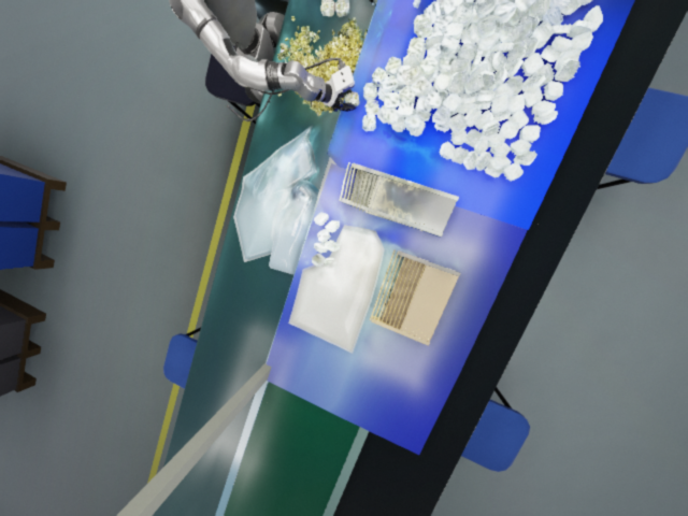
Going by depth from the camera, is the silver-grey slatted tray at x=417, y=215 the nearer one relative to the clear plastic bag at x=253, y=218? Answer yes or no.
yes
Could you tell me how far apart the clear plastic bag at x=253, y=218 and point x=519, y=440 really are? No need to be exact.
60 in
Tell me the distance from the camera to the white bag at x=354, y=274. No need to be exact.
31 in
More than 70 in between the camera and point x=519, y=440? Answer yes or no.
no
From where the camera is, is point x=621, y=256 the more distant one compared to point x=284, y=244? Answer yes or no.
yes
